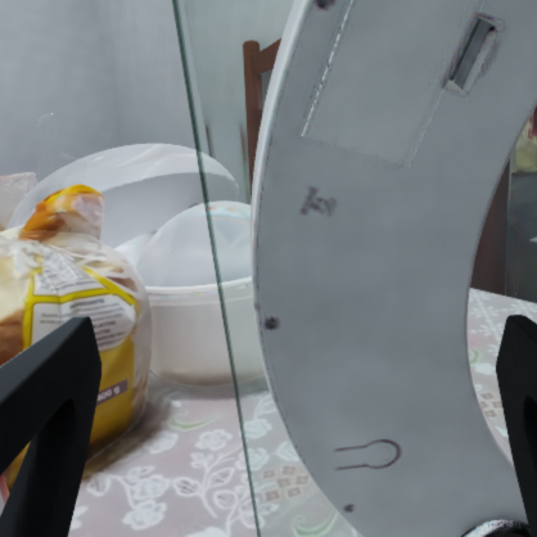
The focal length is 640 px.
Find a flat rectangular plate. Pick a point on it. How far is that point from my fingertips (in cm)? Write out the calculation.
Where the fingertips would meet: pixel (299, 340), depth: about 12.0 cm
Flat rectangular plate: pixel (375, 80), depth: about 11.9 cm
Ahead = object depth - fingertip depth = 11.9 - 12.0 = -0.1 cm
Right of the fingertips: about 1.4 cm
Down from the fingertips: about -4.9 cm
Straight-line distance = sqrt(ahead^2 + right^2 + down^2) = sqrt((-0.1)^2 + 1.4^2 + (-4.9)^2) = 5.1 cm
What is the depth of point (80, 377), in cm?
11.0
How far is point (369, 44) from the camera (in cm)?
11.6
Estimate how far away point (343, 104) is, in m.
0.121
